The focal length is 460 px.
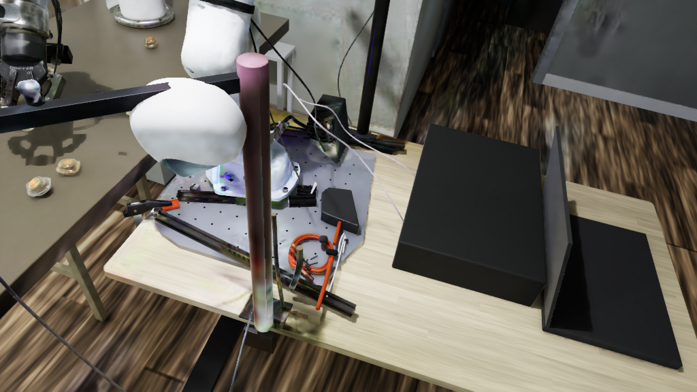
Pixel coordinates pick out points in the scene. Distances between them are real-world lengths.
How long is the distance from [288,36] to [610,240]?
5.814 feet

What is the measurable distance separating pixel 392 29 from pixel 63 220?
1672mm

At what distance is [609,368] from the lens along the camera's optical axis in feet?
2.88

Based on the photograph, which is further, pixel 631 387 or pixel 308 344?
pixel 308 344

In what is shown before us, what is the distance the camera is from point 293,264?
0.94 meters

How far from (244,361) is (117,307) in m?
0.54

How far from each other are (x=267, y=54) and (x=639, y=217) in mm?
1695

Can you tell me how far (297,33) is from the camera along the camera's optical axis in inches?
89.89

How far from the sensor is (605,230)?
1.12 m

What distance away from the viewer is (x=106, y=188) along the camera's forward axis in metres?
0.93

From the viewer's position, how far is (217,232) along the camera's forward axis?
39.47 inches

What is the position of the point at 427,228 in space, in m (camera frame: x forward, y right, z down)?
(0.972, 0.166, 0.068)

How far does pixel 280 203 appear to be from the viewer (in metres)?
1.09

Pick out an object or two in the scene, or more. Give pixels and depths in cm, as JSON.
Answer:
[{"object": "power brick", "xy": [337, 201], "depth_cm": 106.7}, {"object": "orange cord", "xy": [331, 256], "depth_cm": 97.2}, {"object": "laptop", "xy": [610, 315], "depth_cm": 94.3}, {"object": "silver paper towel holder", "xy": [120, 16], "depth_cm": 144.0}, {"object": "wooden chair", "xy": [81, 273], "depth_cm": 150.5}]

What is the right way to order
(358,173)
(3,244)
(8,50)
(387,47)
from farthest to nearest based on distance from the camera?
1. (387,47)
2. (358,173)
3. (8,50)
4. (3,244)

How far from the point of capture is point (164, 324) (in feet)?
5.64

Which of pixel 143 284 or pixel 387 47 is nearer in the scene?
pixel 143 284

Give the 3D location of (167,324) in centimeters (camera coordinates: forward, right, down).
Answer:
(172.0, -67.3, 48.1)
